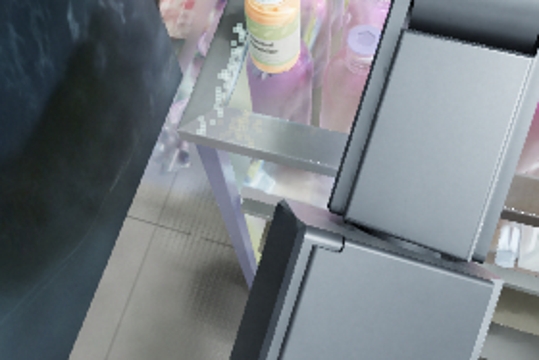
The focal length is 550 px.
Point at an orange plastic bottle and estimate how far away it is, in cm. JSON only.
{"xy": [264, 25], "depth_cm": 47.0}
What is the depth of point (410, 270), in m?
0.25
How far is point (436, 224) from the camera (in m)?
0.26
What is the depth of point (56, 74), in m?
0.99
